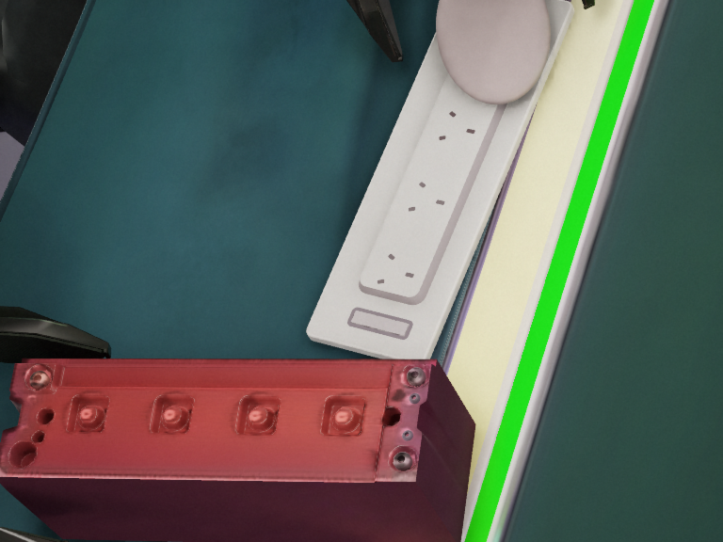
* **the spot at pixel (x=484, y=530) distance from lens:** 1.16 m.
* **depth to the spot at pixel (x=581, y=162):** 1.22 m.
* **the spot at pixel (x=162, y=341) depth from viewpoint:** 1.24 m.
